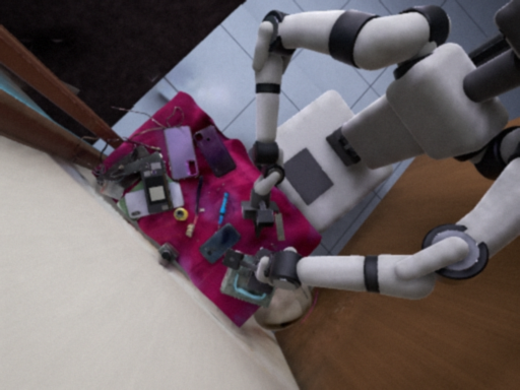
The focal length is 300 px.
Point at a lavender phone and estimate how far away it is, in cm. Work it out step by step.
Pixel: (178, 167)
Opposite edges: (177, 127), (185, 178)
Span in the image = sqrt((185 - 177)^2 + (178 - 127)^2) = 52 px
True span ≈ 16.2 cm
Distance from the camera = focal length * true span / span in the image = 300 * 16.2 / 52 = 93.5 cm
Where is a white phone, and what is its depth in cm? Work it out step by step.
Pixel: (135, 198)
Opposite edges: (133, 192), (140, 217)
Span in the image = sqrt((140 - 133)^2 + (217 - 192)^2) = 26 px
True span ≈ 7.6 cm
Distance from the camera = focal length * true span / span in the image = 300 * 7.6 / 26 = 87.7 cm
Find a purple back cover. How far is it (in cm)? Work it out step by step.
Pixel: (217, 152)
Opposite edges: (202, 130), (227, 173)
Span in the image = sqrt((227 - 202)^2 + (173 - 130)^2) = 50 px
True span ≈ 15.6 cm
Distance from the camera = focal length * true span / span in the image = 300 * 15.6 / 50 = 93.6 cm
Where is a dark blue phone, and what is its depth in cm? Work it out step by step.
Pixel: (221, 244)
Opposite edges: (204, 256), (235, 229)
Span in the image = sqrt((235 - 204)^2 + (256 - 229)^2) = 41 px
True span ≈ 12.3 cm
Distance from the camera = focal length * true span / span in the image = 300 * 12.3 / 41 = 90.0 cm
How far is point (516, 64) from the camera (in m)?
0.455
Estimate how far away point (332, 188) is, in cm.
128.3
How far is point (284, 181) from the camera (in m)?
1.254
